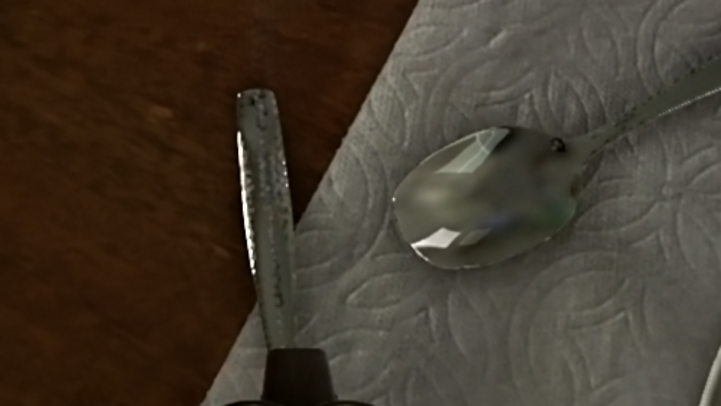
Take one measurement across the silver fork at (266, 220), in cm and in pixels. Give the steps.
Physical size ≈ 1.4 cm
Edges: (244, 223), (291, 218)
Size in the image = √((291 - 244)² + (223 - 218)²) = 47 px
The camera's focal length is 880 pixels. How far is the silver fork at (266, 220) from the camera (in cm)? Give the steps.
Depth = focal length × physical size / size in the image = 880 × 1.4 / 47 = 26.2 cm
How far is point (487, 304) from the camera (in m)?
0.261
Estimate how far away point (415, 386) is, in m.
0.253
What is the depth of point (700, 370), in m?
0.251
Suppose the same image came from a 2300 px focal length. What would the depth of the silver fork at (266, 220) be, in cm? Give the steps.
Depth = focal length × physical size / size in the image = 2300 × 1.4 / 47 = 68.5 cm
